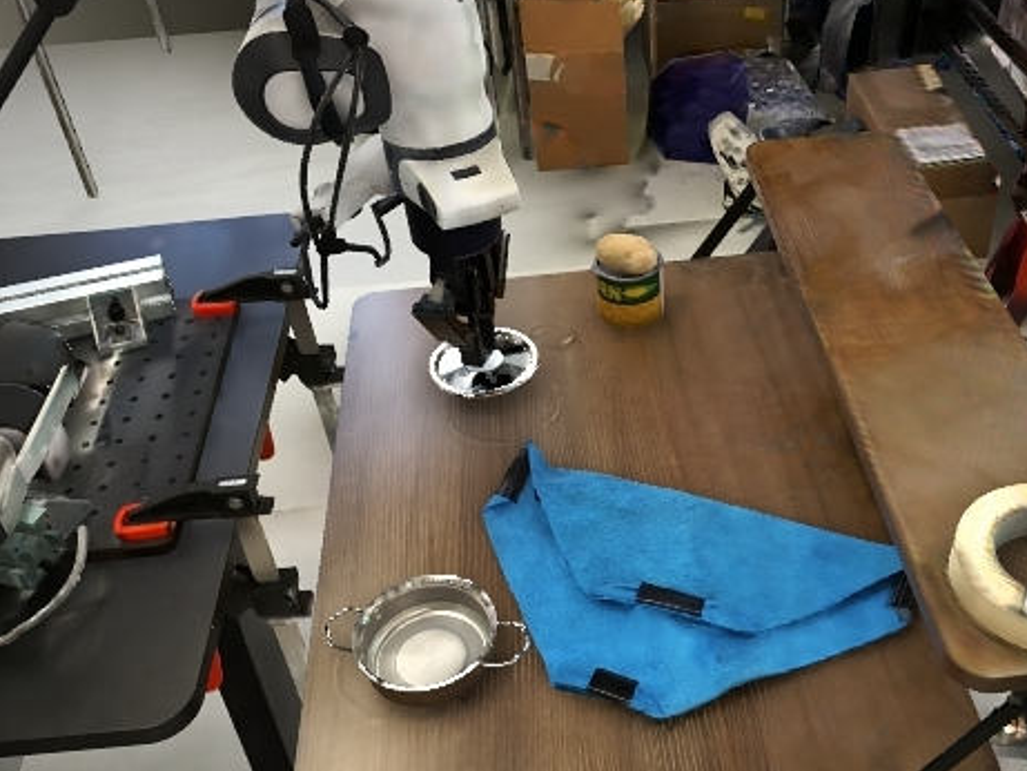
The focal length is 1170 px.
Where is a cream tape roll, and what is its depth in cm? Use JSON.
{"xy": [1023, 513], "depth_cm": 70.1}
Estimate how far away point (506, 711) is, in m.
0.782
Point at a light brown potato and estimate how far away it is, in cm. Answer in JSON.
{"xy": [622, 246], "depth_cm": 107.7}
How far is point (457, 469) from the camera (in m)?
0.969
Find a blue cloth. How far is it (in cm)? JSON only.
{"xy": [664, 645], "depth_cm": 81.8}
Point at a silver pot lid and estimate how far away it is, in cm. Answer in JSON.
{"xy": [522, 350], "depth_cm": 105.4}
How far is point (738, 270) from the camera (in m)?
1.179
